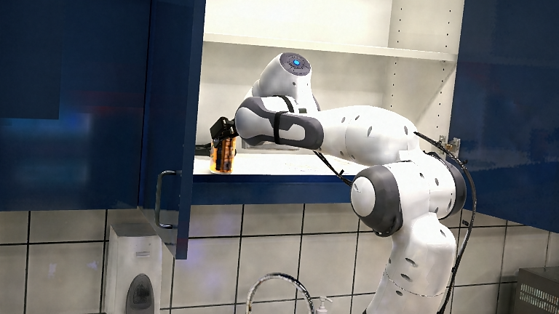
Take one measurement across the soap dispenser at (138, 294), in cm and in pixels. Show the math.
Actual span ≈ 7.0 cm
Endpoints: (127, 294), (153, 294)
Span in pixels = 153 - 127 = 26 px
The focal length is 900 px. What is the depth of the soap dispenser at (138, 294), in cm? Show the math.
Depth = focal length · actual span / span in pixels = 900 · 7.0 / 26 = 242.3 cm
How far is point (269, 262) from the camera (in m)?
2.655
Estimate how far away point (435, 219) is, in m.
1.540
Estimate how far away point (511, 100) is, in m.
2.285
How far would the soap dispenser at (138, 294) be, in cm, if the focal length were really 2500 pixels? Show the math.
Depth = focal length · actual span / span in pixels = 2500 · 7.0 / 26 = 673.1 cm
